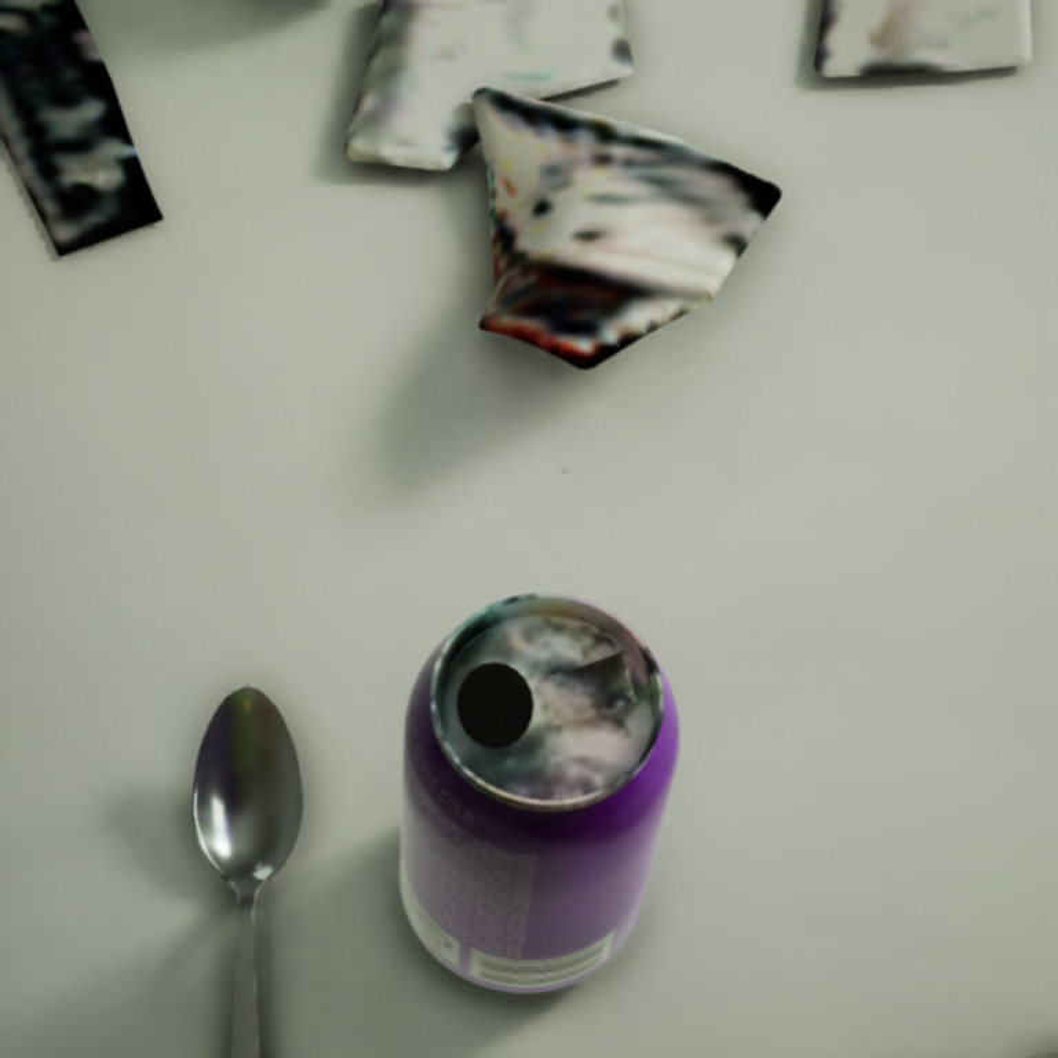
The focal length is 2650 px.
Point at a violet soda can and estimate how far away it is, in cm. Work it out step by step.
Pixel: (536, 752)
Edge pixels: (402, 788), (667, 797)
Span in pixels = sqrt((667 - 402)**2 + (797 - 788)**2) = 265 px
Actual span ~ 6.5 cm
Distance from the camera = focal length * actual span / span in pixels = 2650 * 6.5 / 265 = 65.0 cm
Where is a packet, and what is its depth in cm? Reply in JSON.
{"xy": [577, 194], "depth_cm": 80.7}
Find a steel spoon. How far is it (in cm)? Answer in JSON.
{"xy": [239, 744], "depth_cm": 72.5}
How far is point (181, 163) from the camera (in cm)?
83.3
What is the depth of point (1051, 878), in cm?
73.2
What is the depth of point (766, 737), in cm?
74.8
